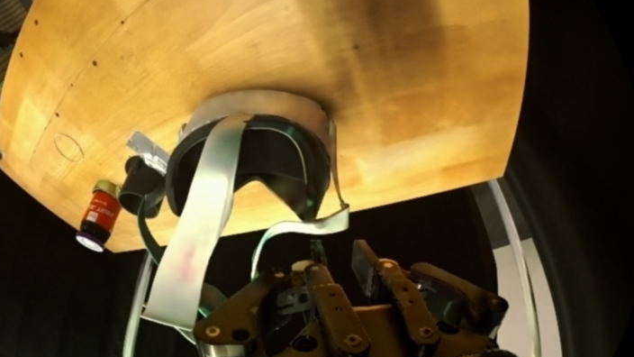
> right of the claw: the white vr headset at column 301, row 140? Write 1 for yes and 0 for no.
0
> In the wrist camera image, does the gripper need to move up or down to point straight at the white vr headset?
Shift up.
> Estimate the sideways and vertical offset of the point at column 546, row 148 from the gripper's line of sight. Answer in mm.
Jog 366 millimeters to the right and 97 millimeters up.
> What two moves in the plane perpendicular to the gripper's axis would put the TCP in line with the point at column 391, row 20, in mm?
Needs 69 millimeters to the right and 203 millimeters up to point at the point at column 391, row 20.
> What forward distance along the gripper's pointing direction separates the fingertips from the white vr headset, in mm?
It's 47 millimeters.
